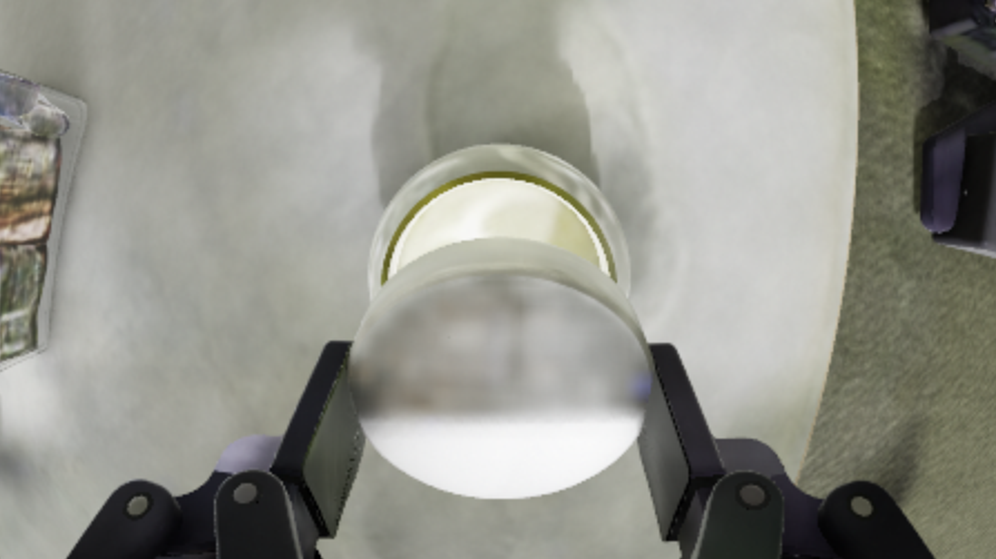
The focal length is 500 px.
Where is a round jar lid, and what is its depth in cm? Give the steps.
Location: (495, 410)
Edges: (354, 338), (648, 397)
Apparent span = √((648 - 354)² + (397 - 338)²) = 300 px
Physical span ≈ 5.9 cm
Distance = focal length × physical span / apparent span = 500 × 5.9 / 300 = 9.8 cm
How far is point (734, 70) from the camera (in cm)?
17.5
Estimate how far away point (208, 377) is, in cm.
19.0
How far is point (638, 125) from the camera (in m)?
0.178
